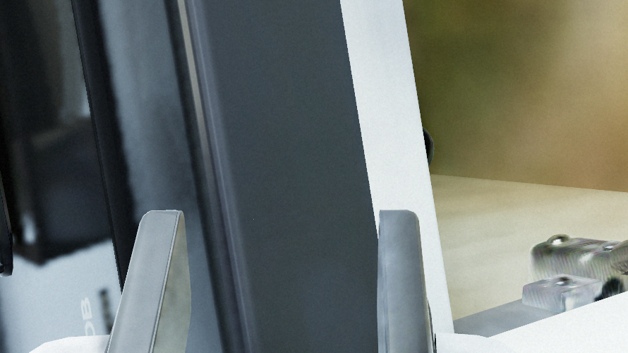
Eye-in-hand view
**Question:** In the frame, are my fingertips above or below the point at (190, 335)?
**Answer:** Above.

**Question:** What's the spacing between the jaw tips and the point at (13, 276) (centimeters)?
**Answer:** 30.7cm.

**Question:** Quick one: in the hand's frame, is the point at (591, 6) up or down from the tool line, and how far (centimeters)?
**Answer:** 11.8cm down.

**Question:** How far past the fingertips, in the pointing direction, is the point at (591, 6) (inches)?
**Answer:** 13.3in.

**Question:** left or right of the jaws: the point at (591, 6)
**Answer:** Right.

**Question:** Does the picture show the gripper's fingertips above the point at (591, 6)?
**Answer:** No.

